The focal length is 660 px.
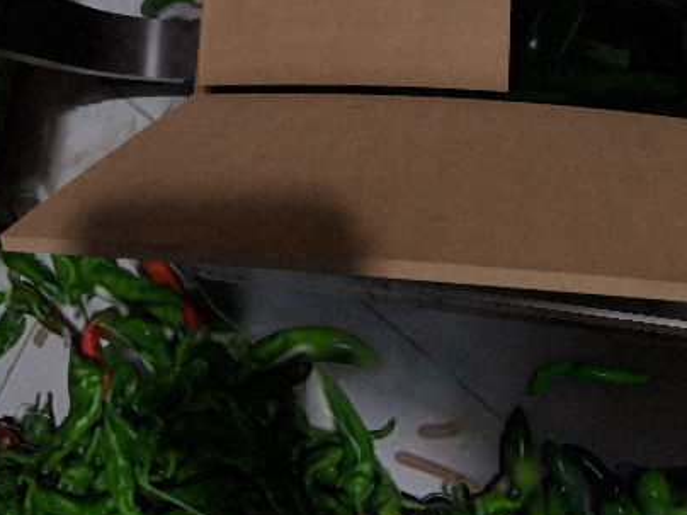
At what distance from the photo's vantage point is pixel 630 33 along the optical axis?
0.625 ft

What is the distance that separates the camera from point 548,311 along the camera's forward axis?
14.49 inches

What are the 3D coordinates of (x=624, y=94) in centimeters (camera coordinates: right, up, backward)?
(7.6, 4.5, -16.3)

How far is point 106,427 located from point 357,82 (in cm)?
41.7

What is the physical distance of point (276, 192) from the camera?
0.114m

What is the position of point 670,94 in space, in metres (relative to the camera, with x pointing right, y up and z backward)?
(0.087, 0.045, -0.158)

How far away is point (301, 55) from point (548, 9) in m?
0.070

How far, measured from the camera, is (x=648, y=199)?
10.8cm

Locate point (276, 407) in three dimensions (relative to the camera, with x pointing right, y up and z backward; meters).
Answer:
(-0.051, -0.113, -0.490)

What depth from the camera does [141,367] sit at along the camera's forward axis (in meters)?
0.508

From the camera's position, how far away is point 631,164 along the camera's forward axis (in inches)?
4.85

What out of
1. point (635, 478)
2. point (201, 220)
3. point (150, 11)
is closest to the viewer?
point (201, 220)

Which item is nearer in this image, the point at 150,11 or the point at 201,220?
the point at 201,220

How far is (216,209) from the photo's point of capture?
0.356 feet

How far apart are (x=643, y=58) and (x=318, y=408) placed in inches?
14.22

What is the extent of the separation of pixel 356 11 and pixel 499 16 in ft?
0.126

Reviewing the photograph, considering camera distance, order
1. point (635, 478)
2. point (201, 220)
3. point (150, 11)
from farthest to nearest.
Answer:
point (150, 11), point (635, 478), point (201, 220)

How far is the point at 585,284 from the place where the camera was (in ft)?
0.284

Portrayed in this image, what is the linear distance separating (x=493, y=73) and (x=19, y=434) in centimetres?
53.8

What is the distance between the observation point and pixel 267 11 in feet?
0.579

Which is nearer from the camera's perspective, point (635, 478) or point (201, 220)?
point (201, 220)

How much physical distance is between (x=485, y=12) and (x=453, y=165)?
0.217 ft
